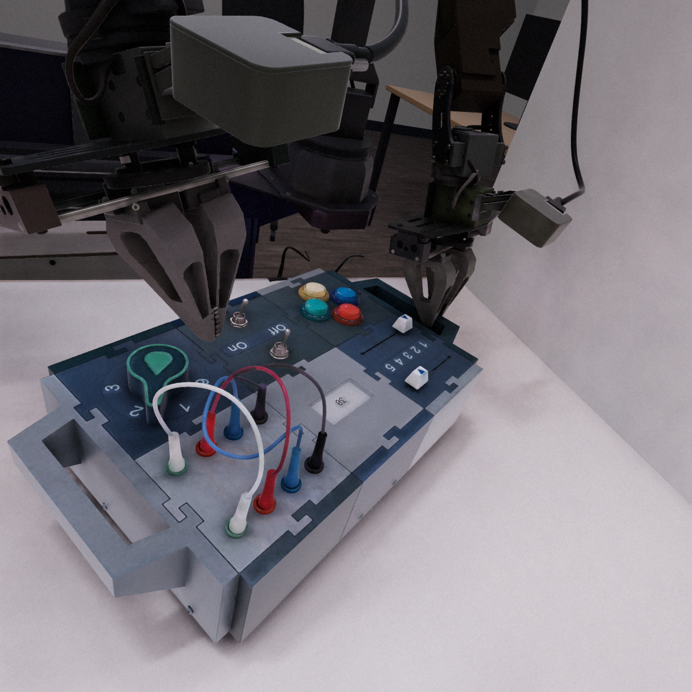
Question: Report the depth value at the surface at (221, 231).
A) 24.8 cm
B) 14.6 cm
C) 42.4 cm
Answer: A)

Question: So how far away from us is the white plug @ (235, 524) in this picture?
A) 47.3 cm
B) 8.3 cm
C) 14.8 cm
D) 26.5 cm
Answer: D)

Question: How far are the white plug @ (235, 524) and the surface at (266, 168) from each other?
A) 58.5 cm
B) 39.8 cm
Answer: A)

Question: Depth-wise, the surface at (264, 215) or the red patch cable @ (275, 472): which comes first?
A) the surface at (264, 215)
B) the red patch cable @ (275, 472)
Answer: B)

Question: Which has the larger distance to the camera, the surface at (338, 465) or the surface at (80, 259)?
A) the surface at (80, 259)
B) the surface at (338, 465)
Answer: A)

Question: Which of the surface at (266, 168) or the surface at (575, 134) is the shorter distance from the camera?
A) the surface at (575, 134)
B) the surface at (266, 168)
Answer: A)

